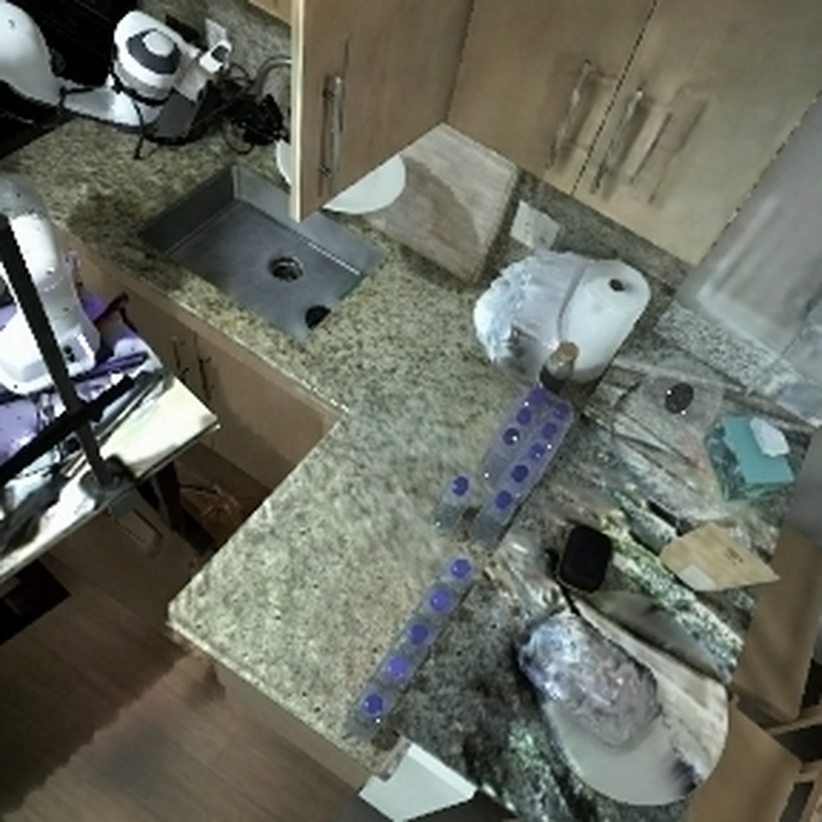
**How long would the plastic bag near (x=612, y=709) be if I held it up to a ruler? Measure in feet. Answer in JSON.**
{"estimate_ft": 0.9}

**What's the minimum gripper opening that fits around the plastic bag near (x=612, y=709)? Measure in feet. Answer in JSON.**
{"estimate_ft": 0.5}

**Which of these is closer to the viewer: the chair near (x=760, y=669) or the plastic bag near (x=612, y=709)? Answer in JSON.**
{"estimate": "plastic bag"}

